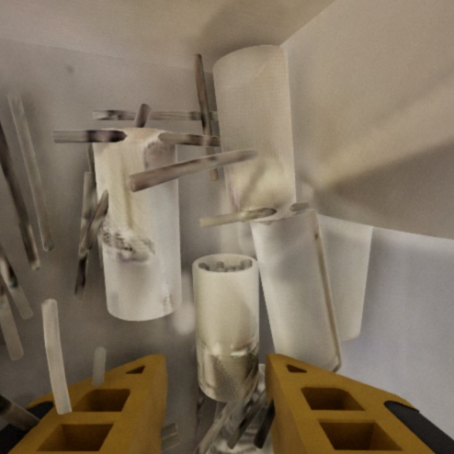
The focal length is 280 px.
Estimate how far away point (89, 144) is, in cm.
7.4
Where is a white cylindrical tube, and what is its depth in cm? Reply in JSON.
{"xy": [228, 371], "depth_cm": 8.2}
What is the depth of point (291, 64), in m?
0.089
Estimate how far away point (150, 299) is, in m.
0.068
